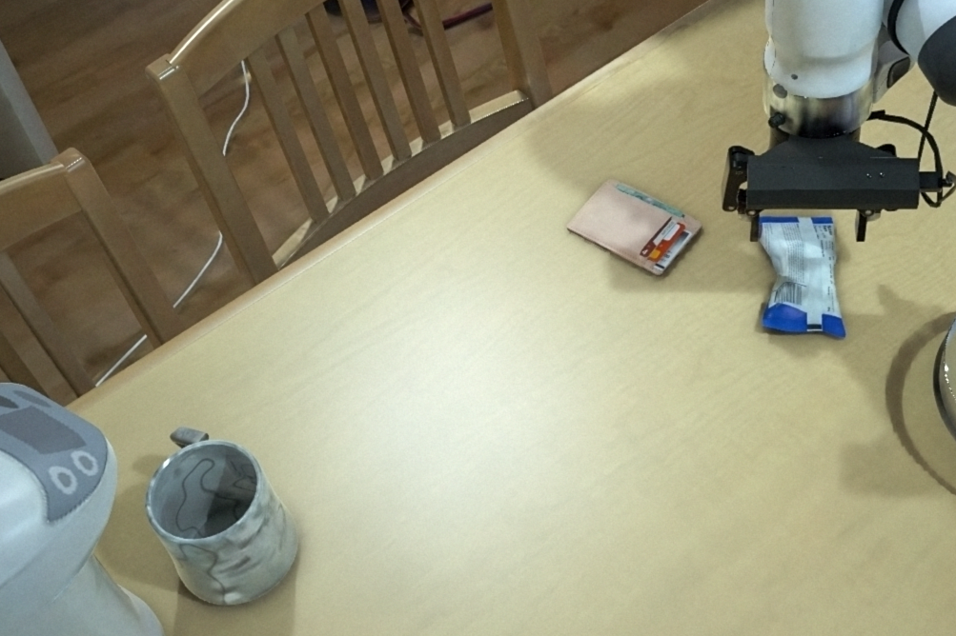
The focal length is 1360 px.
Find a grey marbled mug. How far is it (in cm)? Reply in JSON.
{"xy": [230, 511], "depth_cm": 116.3}
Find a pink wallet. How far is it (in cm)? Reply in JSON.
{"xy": [662, 229], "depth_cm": 130.8}
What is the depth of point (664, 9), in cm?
270.7
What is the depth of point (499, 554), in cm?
111.5
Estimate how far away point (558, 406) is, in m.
1.203
